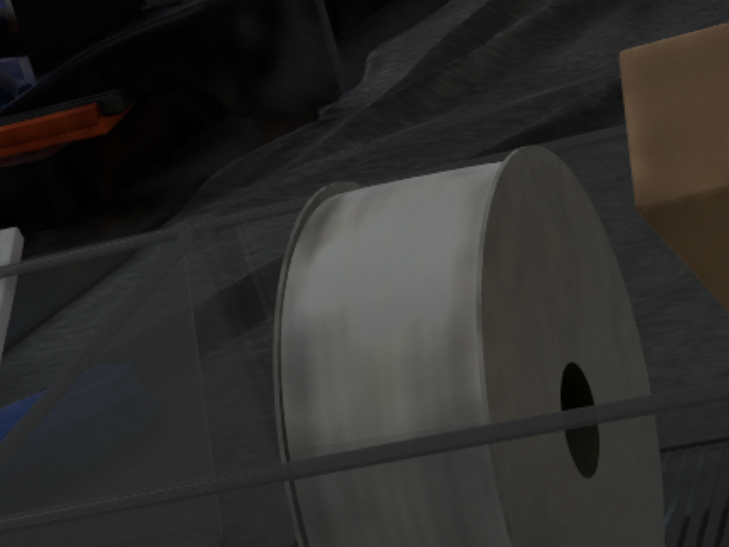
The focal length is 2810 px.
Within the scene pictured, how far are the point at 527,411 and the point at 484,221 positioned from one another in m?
0.025

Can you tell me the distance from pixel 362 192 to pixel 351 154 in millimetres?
362

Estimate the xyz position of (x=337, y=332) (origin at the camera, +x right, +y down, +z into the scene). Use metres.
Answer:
(-0.003, 0.008, 0.360)

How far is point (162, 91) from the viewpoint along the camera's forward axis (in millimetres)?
805

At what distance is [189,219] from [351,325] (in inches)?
14.48

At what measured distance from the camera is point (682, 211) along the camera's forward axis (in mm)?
289

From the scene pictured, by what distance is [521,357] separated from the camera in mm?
364

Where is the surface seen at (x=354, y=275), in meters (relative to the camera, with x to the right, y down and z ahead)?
(-0.001, 0.000, 0.364)

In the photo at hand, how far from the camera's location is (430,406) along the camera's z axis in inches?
13.84

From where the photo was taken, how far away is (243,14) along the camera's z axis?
2.595 ft

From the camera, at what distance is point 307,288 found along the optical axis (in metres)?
0.366

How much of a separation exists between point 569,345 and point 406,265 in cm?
3.5

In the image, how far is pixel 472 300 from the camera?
354 millimetres

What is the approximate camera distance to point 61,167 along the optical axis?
79.3cm

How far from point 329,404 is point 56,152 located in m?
0.445

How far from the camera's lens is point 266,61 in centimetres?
79.3

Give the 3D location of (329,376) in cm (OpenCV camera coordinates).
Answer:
(-0.4, 1.3, 35.8)
